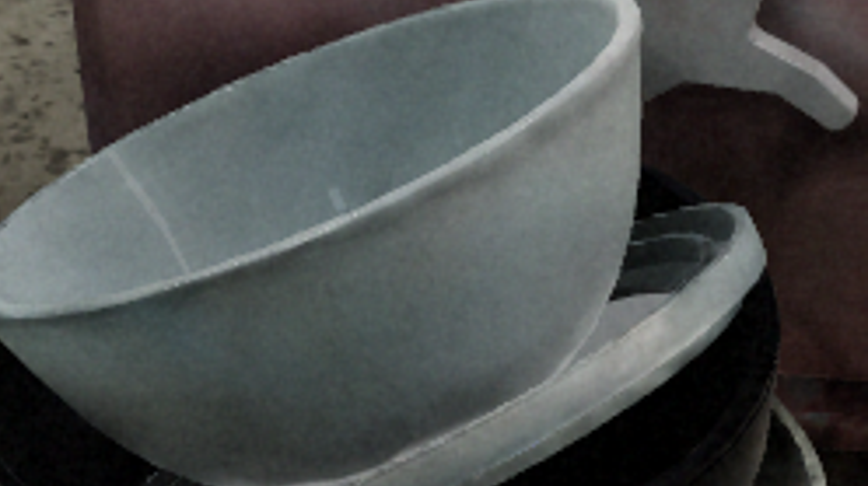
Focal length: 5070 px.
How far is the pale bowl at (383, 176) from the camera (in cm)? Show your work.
True size ~ 12.8 cm
Edges: (60, 398), (640, 108)
Apparent size = sqrt((640 - 60)**2 + (398 - 108)**2) = 648 px
Distance from the camera = focal length * true size / apparent size = 5070 * 12.8 / 648 = 100.1 cm
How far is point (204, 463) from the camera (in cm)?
101.4
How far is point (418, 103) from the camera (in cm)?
109.2
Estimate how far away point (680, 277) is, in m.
1.041
